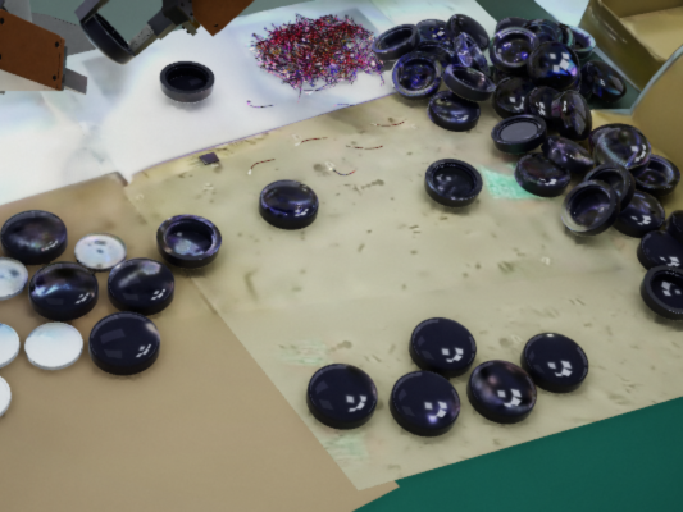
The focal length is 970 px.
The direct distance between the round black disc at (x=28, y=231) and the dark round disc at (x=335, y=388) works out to 33.3 cm.
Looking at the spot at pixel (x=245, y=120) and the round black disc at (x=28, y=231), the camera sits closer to the round black disc at (x=28, y=231).
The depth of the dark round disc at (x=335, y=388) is 85.0 cm.
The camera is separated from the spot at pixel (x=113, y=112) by 109.0 cm.
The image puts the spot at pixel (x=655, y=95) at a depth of 118.5 cm.
